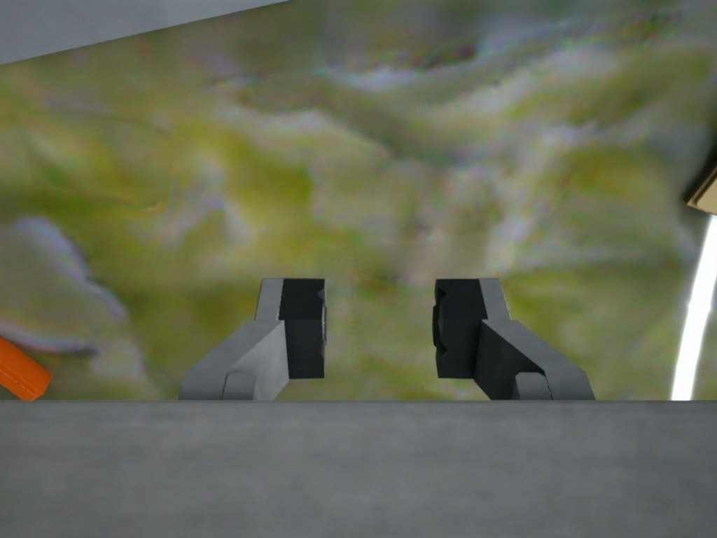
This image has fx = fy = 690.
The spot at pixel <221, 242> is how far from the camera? 22.3 cm.
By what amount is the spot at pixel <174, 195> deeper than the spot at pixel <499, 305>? 6.2 cm.
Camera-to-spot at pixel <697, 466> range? 10.5 cm.
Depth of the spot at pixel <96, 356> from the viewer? 25.4 cm.
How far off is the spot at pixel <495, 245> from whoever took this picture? 22.3 cm.
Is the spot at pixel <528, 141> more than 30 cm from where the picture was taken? No.
